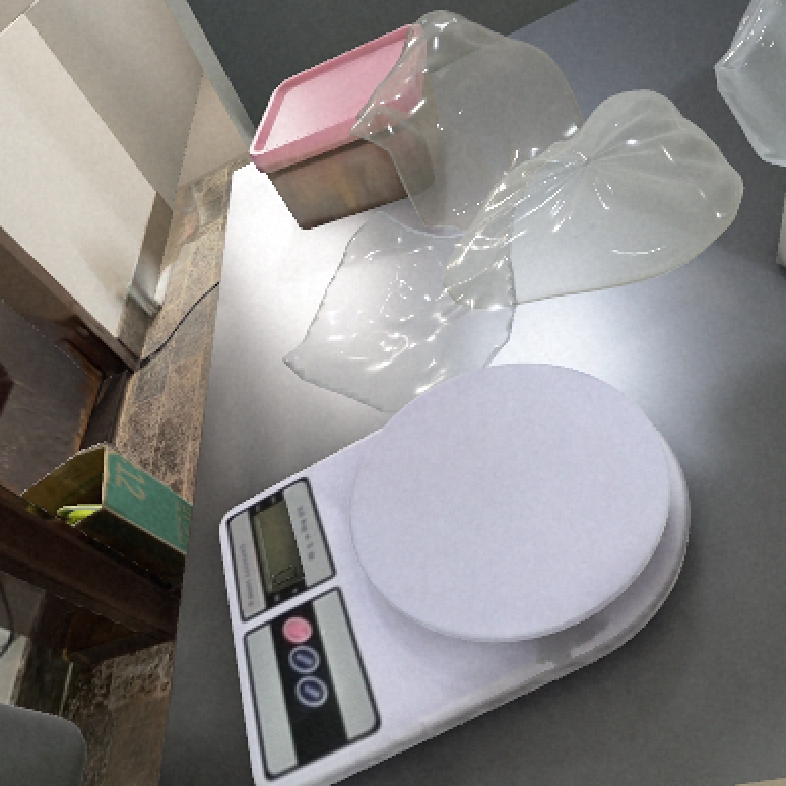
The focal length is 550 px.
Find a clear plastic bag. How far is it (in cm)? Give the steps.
Pixel: (598, 234)
Edge pixels: (507, 286), (706, 135)
Apparent size = sqrt((706 - 507)**2 + (286 - 135)**2) = 250 px
Real size ~ 14.0 cm
Depth = focal length * real size / apparent size = 550 * 14.0 / 250 = 30.8 cm
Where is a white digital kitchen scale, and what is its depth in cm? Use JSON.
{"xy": [579, 522], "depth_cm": 21.6}
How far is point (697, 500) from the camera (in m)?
0.242
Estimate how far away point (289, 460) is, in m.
0.355
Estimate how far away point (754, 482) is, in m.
0.238
